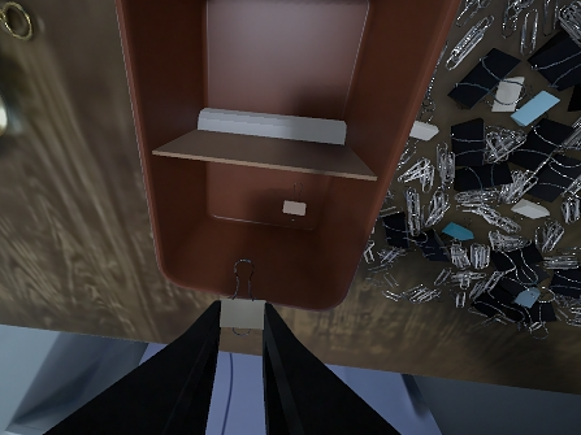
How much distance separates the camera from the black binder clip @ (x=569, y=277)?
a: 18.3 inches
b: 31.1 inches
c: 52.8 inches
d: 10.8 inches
d
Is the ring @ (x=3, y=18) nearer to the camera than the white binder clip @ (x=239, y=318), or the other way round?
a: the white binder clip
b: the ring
a
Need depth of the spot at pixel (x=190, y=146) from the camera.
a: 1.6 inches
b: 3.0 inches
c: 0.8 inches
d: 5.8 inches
d
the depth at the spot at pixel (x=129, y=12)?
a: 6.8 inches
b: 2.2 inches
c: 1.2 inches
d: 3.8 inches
d
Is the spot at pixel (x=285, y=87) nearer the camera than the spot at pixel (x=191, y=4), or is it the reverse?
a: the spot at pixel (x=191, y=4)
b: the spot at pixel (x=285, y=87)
a
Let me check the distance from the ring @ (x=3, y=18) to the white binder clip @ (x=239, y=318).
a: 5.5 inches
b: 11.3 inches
b
